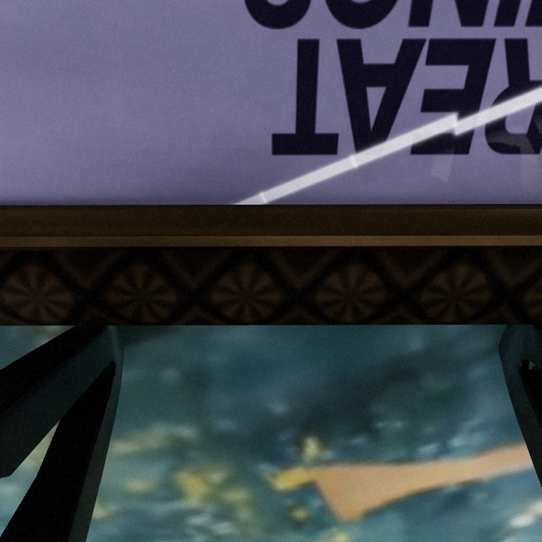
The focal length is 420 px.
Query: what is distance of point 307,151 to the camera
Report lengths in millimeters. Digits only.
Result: 76
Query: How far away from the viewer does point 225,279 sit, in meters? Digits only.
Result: 0.083
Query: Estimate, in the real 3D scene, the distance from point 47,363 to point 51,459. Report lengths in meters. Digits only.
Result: 0.026
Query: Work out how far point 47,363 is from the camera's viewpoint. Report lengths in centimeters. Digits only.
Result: 7.5
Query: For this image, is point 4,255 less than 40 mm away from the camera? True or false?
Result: False
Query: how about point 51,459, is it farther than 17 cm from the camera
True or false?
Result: False
